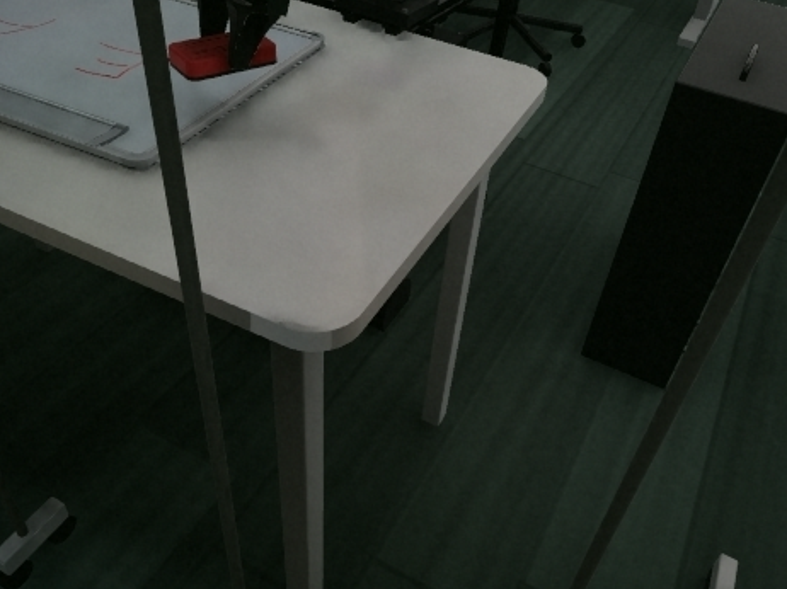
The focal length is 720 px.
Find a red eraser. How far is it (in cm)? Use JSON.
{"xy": [213, 50], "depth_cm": 77.0}
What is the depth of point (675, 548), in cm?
131.7
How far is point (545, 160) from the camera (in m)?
2.30
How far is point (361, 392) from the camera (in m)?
1.52
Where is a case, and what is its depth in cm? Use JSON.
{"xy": [707, 118], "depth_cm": 122.4}
